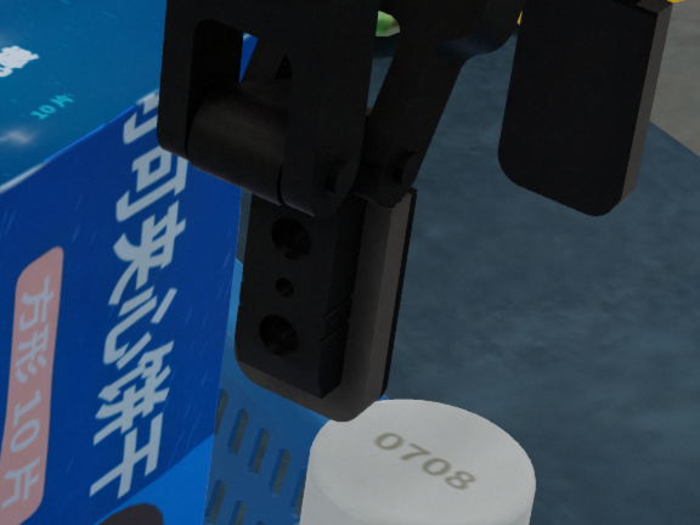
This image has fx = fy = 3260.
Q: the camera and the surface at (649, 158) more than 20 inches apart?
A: Yes.
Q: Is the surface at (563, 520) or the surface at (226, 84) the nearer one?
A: The surface at (226, 84).
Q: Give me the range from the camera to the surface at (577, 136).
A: 20.2 inches.
